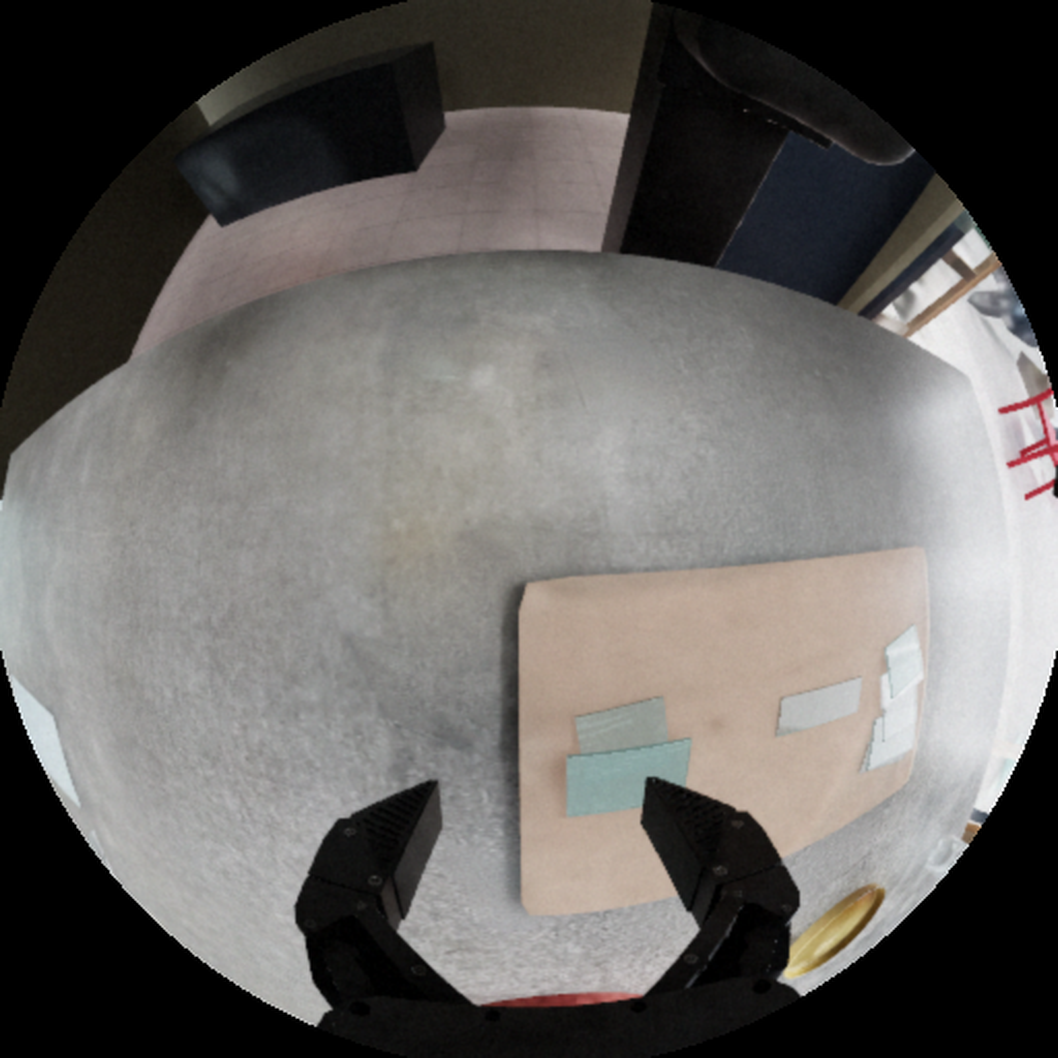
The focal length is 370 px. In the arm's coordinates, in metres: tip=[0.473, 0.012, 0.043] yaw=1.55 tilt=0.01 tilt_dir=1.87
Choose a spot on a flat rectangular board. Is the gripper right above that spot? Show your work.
Flat rectangular board: at (602, 862)
Going straight down, the gripper lands at: (539, 765)
Error right in the image ≈ 0.040 m
Error up in the image ≈ -0.080 m
Image right, in the arm's axes = (cos(yaw), sin(yaw)) = (cos(1.55), sin(1.55)) = (0.021, 1.000)
Image up, in the arm's axes = (-sin(yaw), cos(yaw)) = (-1.000, 0.021)
Move = error right · image right + error up · image up = 0.040 · (0.021, 1.000) + (-0.080) · (-1.000, 0.021) = (0.081, 0.038) m
New position = tip + move = (0.473, 0.012) + (0.081, 0.038) = (0.554, 0.050) m
Distance to move = √(0.081² + 0.038²) = 0.089 m
Lined up (within 0.02 m)? 0.089 ≥ 0.02, so no
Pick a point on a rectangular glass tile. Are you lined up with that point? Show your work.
Rectangular glass tile: at (625, 771)
Going straight down, the gripper lands at: (539, 765)
Error right in the image ≈ 0.047 m
Error up in the image ≈ -0.004 m
Image right, in the arm's axes = (cos(yaw), sin(yaw)) = (cos(1.55), sin(1.55)) = (0.021, 1.000)
Image up, in the arm's axes = (-sin(yaw), cos(yaw)) = (-1.000, 0.021)
Move = error right · image right + error up · image up = 0.047 · (0.021, 1.000) + (-0.004) · (-1.000, 0.021) = (0.005, 0.047) m
New position = tip + move = (0.473, 0.012) + (0.005, 0.047) = (0.478, 0.059) m
Distance to move = √(0.005² + 0.047²) = 0.047 m
Lined up (within 0.02 m)? 0.047 ≥ 0.02, so no
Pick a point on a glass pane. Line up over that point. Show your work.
Glass pane: at (908, 664)
Going straight down, the gripper lands at: (539, 765)
Error right in the image ≈ 0.306 m
Error up in the image ≈ 0.019 m
Image right, in the arm's axes = (cos(yaw), sin(yaw)) = (cos(1.55), sin(1.55)) = (0.021, 1.000)
Image up, in the arm's axes = (-sin(yaw), cos(yaw)) = (-1.000, 0.021)
Move = error right · image right + error up · image up = 0.306 · (0.021, 1.000) + 0.019 · (-1.000, 0.021) = (-0.013, 0.306) m
New position = tip + move = (0.473, 0.012) + (-0.013, 0.306) = (0.460, 0.318) m
Distance to move = √((-0.013)² + 0.306²) = 0.306 m
Lined up to begin with (within 0.02 m)? 0.306 ≥ 0.02, so no
